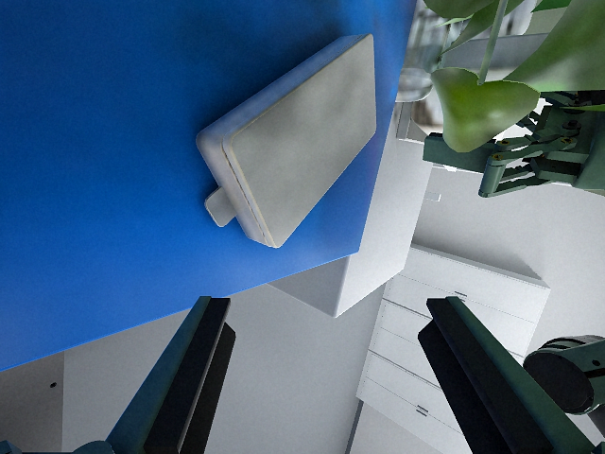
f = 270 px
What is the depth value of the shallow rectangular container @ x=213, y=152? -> 0.148 m.
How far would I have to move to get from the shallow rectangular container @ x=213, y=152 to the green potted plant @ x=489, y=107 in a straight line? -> 0.130 m.
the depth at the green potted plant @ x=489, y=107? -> 0.104 m.
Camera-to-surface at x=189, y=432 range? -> 0.074 m.
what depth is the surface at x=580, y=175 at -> 0.181 m.
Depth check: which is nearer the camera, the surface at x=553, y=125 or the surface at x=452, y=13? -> The surface at x=452, y=13.
